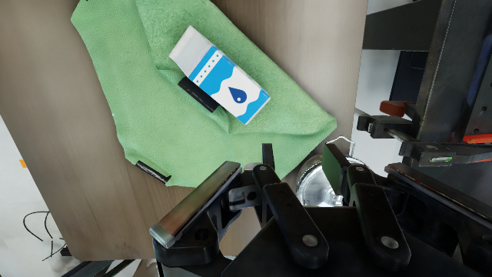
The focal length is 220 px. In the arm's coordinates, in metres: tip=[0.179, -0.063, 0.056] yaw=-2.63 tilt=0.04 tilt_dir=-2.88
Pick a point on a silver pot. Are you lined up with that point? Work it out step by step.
Silver pot: pixel (313, 160)
Spot straight below the gripper: (279, 114)
Error right in the picture ≈ 0.045 m
Error up in the picture ≈ -0.059 m
Picture right, in the arm's axes = (cos(yaw), sin(yaw)) = (cos(-2.63), sin(-2.63)) = (-0.872, -0.490)
Picture up, in the arm's axes = (-sin(yaw), cos(yaw)) = (0.490, -0.872)
Move = error right × picture right + error up × picture up = 0.045 × (-0.872, -0.490) + (-0.059) × (0.490, -0.872) = (-0.068, 0.029) m
New position = tip + move = (0.179, -0.063) + (-0.068, 0.029) = (0.111, -0.034) m
Length of the move = √((-0.068)² + 0.029²) = 0.074 m
Lined up (within 0.02 m)? 0.074 ≥ 0.02, so no
